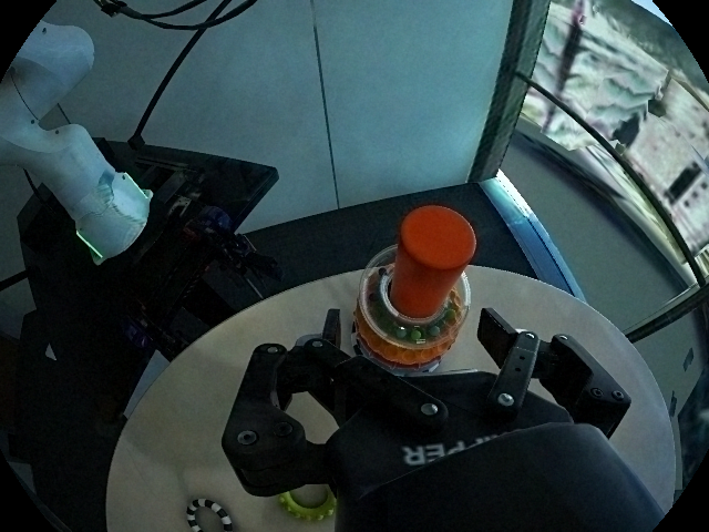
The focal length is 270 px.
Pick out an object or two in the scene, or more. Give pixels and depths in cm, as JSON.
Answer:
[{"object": "clear ring", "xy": [453, 313], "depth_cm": 17.5}, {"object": "green ring", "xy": [302, 512], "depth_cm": 19.5}]

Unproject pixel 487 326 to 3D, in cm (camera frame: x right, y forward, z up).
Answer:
(7.8, 14.5, -3.5)

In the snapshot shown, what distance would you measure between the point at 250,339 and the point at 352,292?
0.447 feet

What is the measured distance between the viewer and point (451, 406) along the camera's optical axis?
3.03 inches

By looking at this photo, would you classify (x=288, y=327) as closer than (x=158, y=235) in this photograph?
Yes

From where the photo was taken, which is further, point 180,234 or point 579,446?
point 180,234

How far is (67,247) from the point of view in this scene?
475 millimetres

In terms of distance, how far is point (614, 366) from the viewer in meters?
0.248

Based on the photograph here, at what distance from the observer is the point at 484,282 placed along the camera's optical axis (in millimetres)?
328

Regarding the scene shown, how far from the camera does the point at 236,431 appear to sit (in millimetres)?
62

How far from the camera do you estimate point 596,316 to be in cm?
28.9

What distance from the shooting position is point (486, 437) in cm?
6.2

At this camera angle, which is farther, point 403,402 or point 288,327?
point 288,327

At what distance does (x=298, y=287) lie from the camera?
0.336m

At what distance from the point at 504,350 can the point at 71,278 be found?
0.832m

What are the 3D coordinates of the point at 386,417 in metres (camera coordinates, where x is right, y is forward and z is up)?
(0.010, 0.074, -0.046)

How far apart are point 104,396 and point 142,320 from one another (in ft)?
0.594

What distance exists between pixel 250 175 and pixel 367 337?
466mm
